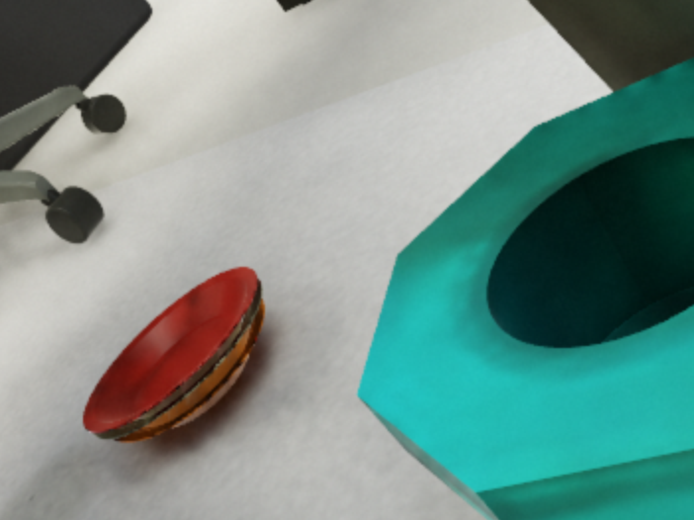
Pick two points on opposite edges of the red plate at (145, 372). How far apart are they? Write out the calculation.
Physical span ≈ 17.3 cm
Edge pixels: (92, 432), (253, 270)
Span in the image = √((253 − 92)² + (432 − 270)²) = 228 px
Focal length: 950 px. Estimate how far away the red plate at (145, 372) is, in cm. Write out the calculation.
Distance from the camera = focal length × physical span / span in the image = 950 × 17.3 / 228 = 72.1 cm
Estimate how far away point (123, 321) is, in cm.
95.2
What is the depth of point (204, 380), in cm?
66.2
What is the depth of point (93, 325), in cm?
99.4
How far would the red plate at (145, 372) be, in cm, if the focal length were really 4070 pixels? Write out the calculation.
Distance from the camera = focal length × physical span / span in the image = 4070 × 17.3 / 228 = 308.8 cm
